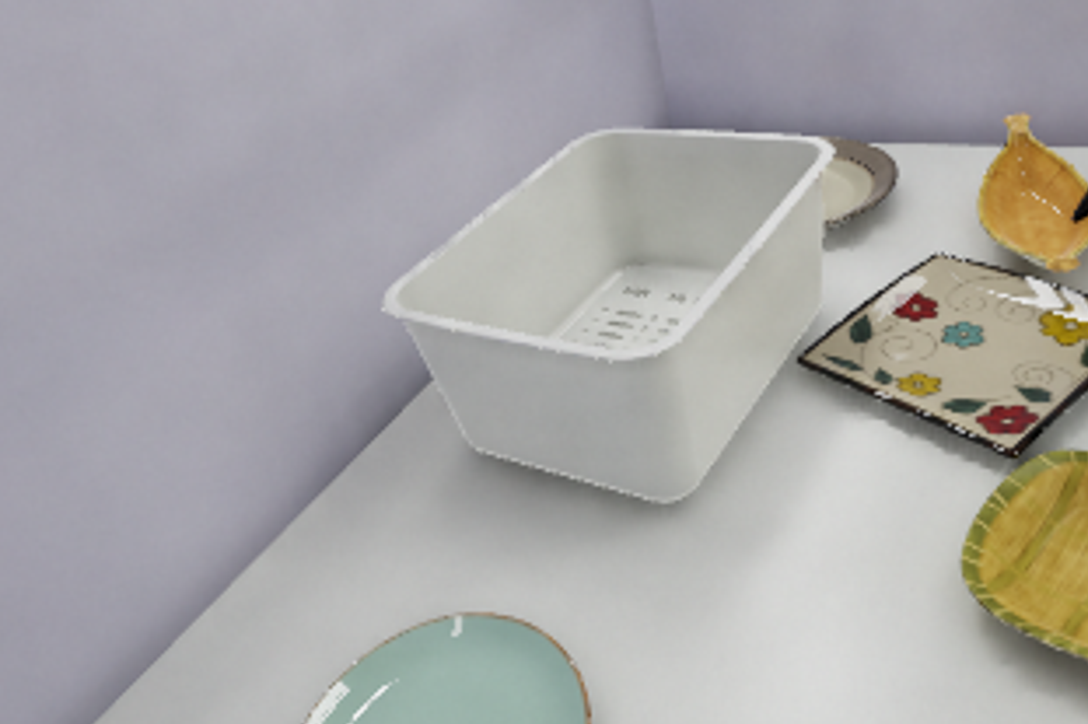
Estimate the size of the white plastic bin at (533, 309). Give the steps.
Real size ≈ 39.3 cm
Edges: (472, 443), (832, 156)
Apparent size = √((832 − 472)² + (443 − 156)²) = 460 px
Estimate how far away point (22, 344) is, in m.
0.644
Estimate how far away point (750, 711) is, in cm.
61.1
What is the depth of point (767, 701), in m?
0.615
